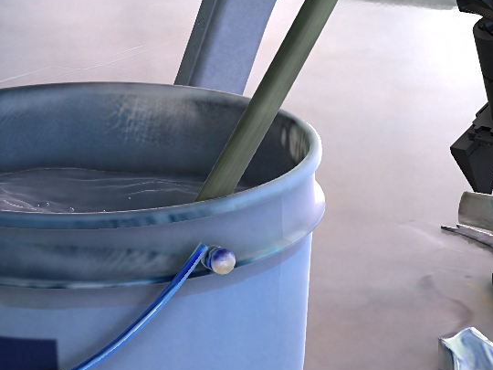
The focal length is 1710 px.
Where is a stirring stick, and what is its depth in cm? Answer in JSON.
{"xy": [274, 92], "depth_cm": 91.9}
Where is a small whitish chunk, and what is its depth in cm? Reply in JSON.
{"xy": [474, 360], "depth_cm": 147.1}
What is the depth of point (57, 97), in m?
1.202
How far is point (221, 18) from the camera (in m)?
1.523
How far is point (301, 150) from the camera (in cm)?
111.3
